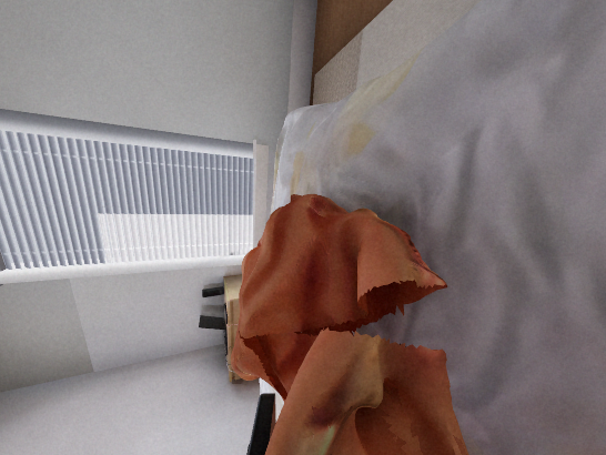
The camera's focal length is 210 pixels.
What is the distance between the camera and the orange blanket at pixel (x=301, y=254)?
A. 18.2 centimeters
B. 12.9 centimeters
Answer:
A
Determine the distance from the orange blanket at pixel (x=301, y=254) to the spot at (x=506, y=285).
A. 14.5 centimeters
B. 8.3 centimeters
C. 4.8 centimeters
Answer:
A
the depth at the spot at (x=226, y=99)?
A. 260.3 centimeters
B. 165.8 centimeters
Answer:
B
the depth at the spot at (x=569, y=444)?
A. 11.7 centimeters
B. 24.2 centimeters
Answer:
A
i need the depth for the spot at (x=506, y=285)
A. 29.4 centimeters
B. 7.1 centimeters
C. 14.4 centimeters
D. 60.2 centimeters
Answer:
C
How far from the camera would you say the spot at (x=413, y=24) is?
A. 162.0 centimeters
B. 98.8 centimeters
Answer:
B
